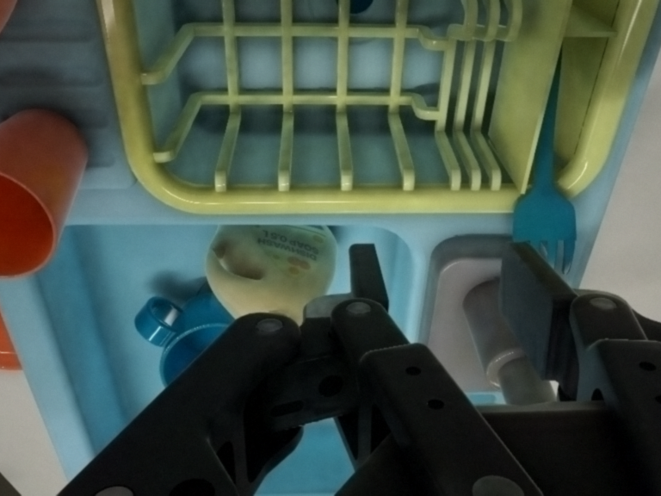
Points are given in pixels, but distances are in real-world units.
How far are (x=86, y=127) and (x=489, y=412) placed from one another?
185 millimetres

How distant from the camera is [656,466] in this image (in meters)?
0.075

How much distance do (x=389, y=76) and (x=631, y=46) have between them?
0.104 meters

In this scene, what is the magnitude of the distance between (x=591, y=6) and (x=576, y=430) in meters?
0.185

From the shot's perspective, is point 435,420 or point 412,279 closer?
point 435,420

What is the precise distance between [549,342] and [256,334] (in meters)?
0.067

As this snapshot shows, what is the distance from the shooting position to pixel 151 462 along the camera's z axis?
0.271 feet

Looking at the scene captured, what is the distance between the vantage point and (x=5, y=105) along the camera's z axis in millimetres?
217

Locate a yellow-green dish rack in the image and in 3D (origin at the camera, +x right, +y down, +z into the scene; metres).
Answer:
(596, 101), at (0.098, -0.054, 0.222)

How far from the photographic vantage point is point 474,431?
3.17 inches

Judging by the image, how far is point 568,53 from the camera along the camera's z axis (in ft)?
0.789

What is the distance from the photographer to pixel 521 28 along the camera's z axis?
0.771 feet

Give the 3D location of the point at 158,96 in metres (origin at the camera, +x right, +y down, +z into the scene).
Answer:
(-0.068, -0.060, 0.238)

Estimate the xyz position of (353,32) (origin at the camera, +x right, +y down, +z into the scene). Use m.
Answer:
(0.010, -0.092, 0.259)

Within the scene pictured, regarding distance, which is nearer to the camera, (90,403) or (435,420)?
(435,420)

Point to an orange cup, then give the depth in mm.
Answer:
[19,205], 219 mm

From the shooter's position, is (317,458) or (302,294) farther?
(317,458)

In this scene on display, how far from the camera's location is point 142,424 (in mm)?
90

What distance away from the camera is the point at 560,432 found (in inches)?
3.56
